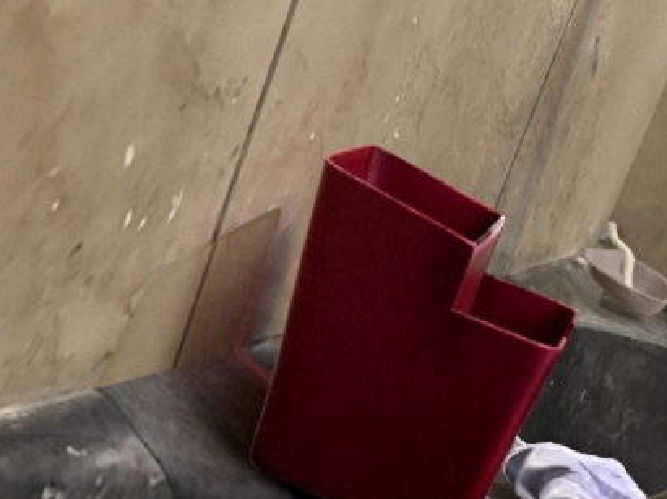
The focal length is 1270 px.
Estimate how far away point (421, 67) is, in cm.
60.7
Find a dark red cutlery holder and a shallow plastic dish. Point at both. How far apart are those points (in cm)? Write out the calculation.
Dark red cutlery holder: at (401, 352), depth ≈ 46.4 cm
Shallow plastic dish: at (609, 269), depth ≈ 105.0 cm
Gap in the image plane ≈ 24.9 cm
Depth gap = 105.0 - 46.4 = 58.6 cm
Straight-line distance = sqrt(gap in the image plane^2 + depth gap^2) = sqrt(24.9^2 + 58.6^2) = 63.7 cm
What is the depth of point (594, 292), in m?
1.029
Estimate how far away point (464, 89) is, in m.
0.671
